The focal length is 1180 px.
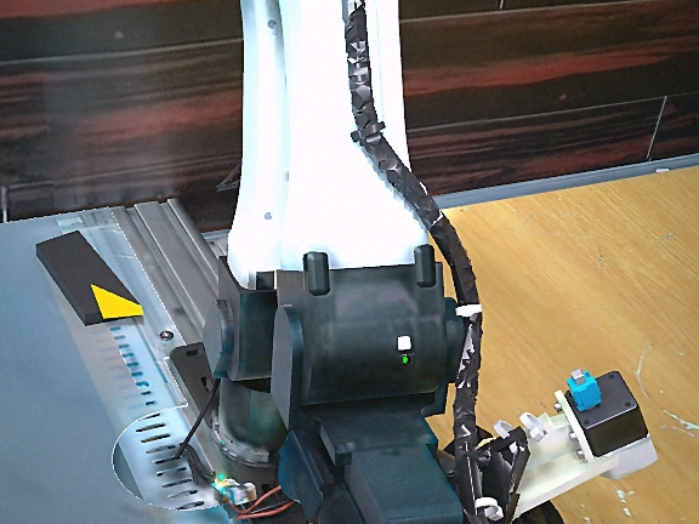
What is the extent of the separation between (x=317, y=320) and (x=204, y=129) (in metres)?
0.512

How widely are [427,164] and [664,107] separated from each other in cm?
28.0

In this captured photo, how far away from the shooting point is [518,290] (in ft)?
3.235

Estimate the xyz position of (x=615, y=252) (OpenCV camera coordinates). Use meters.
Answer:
(0.234, -0.008, 1.049)

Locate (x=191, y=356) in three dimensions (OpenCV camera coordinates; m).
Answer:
(-0.113, 0.067, 0.840)

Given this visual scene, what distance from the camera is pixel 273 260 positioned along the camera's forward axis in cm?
66.7

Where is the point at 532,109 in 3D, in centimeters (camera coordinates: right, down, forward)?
(17.9, -15.0, 116.7)

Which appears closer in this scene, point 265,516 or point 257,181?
point 257,181

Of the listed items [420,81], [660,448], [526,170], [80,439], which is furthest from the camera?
[526,170]

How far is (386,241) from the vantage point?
0.543 metres

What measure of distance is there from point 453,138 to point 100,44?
37.3 centimetres

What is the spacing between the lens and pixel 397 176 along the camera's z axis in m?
0.534

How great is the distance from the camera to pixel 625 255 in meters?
1.047

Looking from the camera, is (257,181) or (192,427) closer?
(257,181)

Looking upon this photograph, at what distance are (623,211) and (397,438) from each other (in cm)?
62.1

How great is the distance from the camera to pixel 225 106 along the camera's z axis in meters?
1.008

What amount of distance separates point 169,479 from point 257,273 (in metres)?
0.170

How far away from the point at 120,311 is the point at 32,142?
175mm

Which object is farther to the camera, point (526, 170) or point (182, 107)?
point (526, 170)

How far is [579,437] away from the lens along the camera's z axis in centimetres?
59.8

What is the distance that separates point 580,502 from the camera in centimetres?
78.5

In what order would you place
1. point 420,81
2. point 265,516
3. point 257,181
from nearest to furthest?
point 257,181, point 265,516, point 420,81

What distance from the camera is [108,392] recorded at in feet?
2.670
